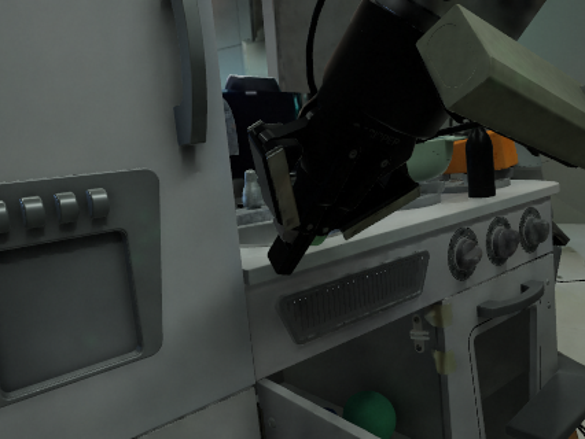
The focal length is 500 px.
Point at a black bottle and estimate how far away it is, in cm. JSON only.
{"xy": [479, 146], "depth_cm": 60.0}
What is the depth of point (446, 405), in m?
0.542
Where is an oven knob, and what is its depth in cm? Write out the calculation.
Position in the image: (466, 248)
Endpoints: (468, 240), (468, 270)
Apparent size = 270 - 240 = 30 px
Physical size ≈ 3.2 cm
Distance from the camera = focal length · physical size / apparent size = 500 · 3.2 / 30 = 53.3 cm
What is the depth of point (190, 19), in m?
0.304
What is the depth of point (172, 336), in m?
0.337
